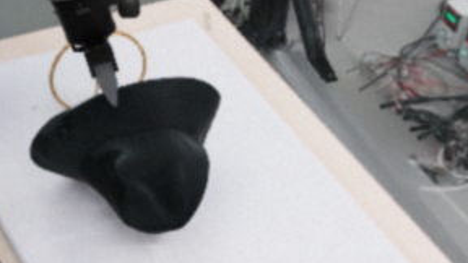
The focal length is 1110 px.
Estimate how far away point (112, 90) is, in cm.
146.7
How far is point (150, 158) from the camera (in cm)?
154.8
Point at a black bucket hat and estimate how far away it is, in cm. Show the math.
Pixel: (119, 156)
Opposite edges: (86, 99), (207, 180)
Apparent size = √((207 − 86)² + (180 − 99)²) = 146 px
Physical size ≈ 21.2 cm
Depth = focal length × physical size / apparent size = 1110 × 21.2 / 146 = 161.2 cm
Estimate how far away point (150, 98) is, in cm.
153.1
